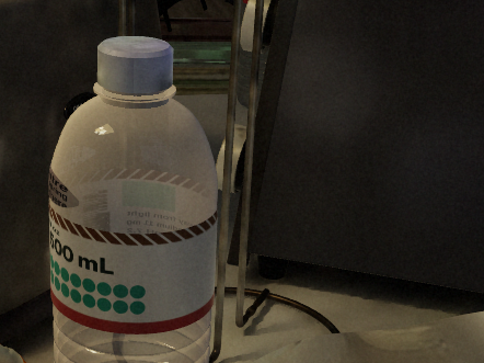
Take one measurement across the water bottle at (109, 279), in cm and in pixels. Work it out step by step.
Real size ≈ 6.1 cm
Opposite edges: (50, 279), (214, 279)
Apparent size = 214 − 50 = 164 px
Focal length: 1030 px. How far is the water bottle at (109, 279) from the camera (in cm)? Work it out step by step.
Depth = focal length × real size / apparent size = 1030 × 6.1 / 164 = 38.3 cm
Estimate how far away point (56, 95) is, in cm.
54.1
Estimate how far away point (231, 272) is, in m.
0.64
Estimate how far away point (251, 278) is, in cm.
63.8
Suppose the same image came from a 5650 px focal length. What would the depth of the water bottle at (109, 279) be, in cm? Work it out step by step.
Depth = focal length × real size / apparent size = 5650 × 6.1 / 164 = 210.2 cm
